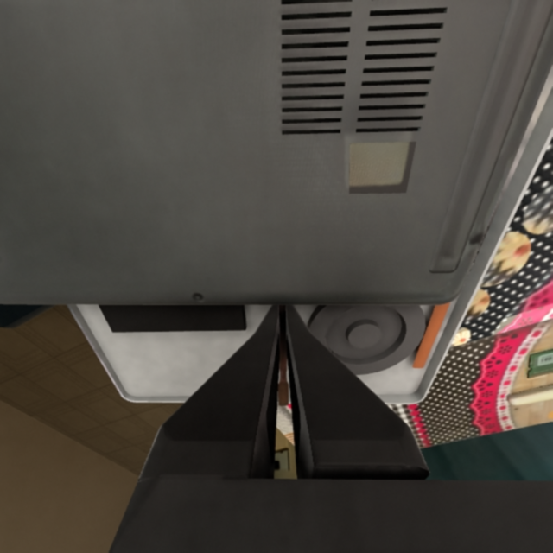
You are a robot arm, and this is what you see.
1. distance from camera to the green memory module near (542, 366)?
17.1 cm.
2. distance from camera to point (532, 68)?
6.3 cm.
3. distance from camera to point (13, 51)?
6.5 cm.
4. distance from camera to point (492, 123)?
6.9 cm.
5. distance from camera to point (44, 129)?
7.4 cm.
6. distance from camera to point (14, 345)?
121.0 cm.
